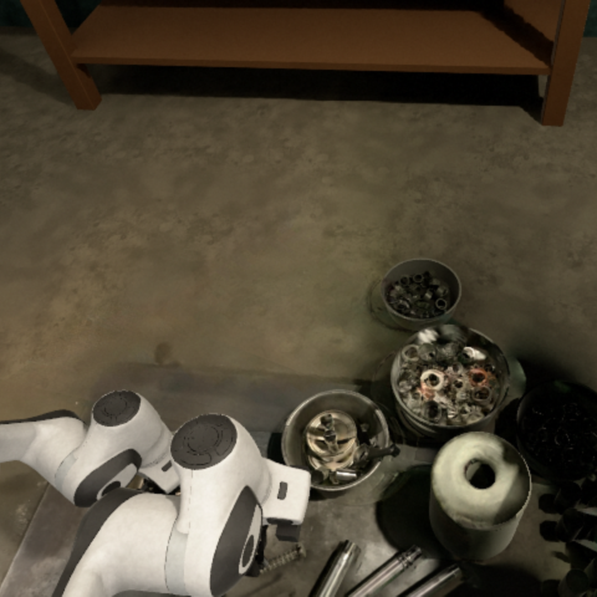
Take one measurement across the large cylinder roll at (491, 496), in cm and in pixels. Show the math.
True size ~ 16.9 cm
Opposite edges: (430, 494), (529, 498)
Size in the image = sqrt((529 - 430)**2 + (498 - 494)**2) = 99 px
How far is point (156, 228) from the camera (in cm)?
175.6
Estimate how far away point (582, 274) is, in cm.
157.3
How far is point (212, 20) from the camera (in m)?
2.110
